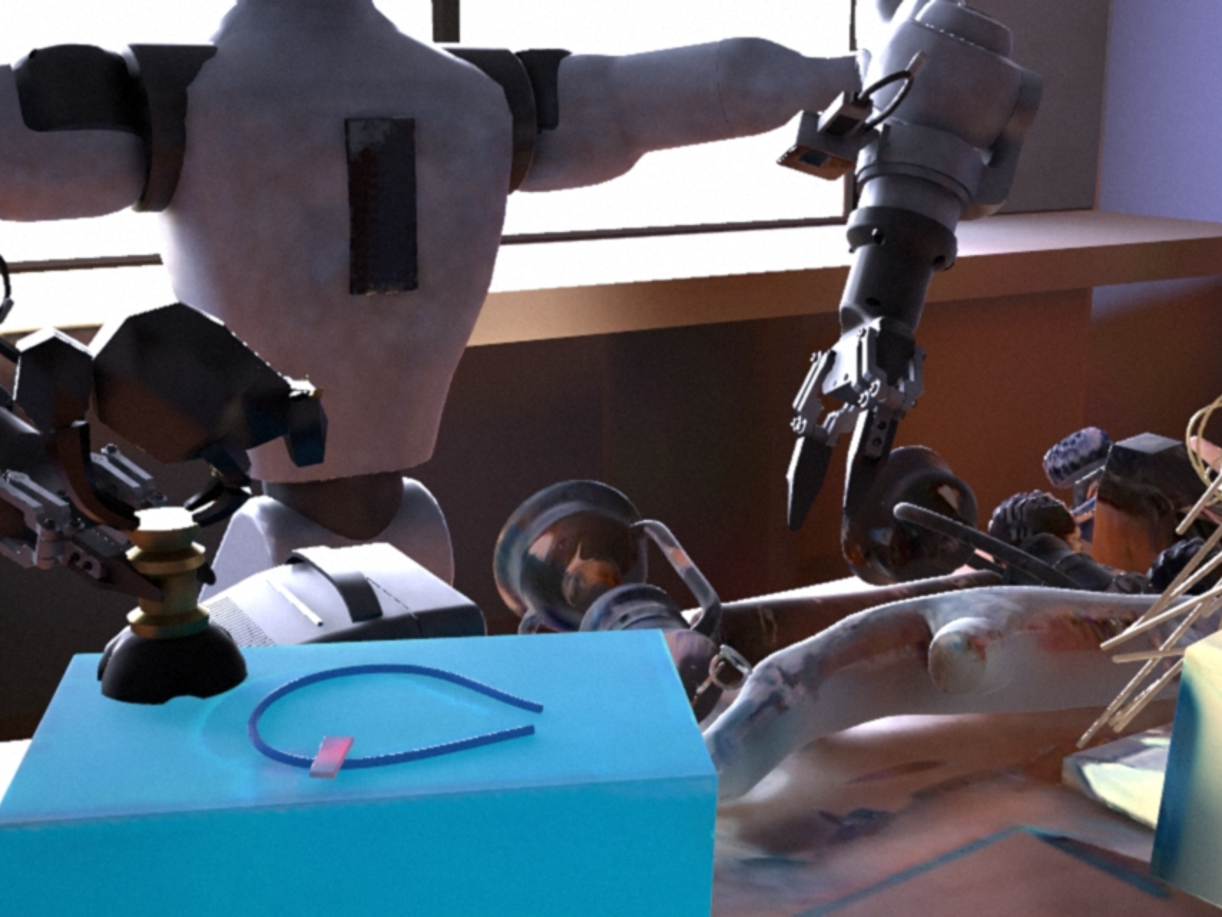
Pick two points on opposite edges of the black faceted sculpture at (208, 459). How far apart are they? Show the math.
Physical size ≈ 13.2 cm
Endpoints: (77, 508), (326, 416)
Size in the image = √((326 - 77)² + (508 - 416)²) = 265 px
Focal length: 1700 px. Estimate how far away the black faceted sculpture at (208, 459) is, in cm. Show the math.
Depth = focal length × physical size / size in the image = 1700 × 13.2 / 265 = 84.7 cm
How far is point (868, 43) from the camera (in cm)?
135.6
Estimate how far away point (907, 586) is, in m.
1.470
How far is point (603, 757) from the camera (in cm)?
83.0
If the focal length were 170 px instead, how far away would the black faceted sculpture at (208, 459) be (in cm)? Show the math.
Depth = focal length × physical size / size in the image = 170 × 13.2 / 265 = 8.5 cm
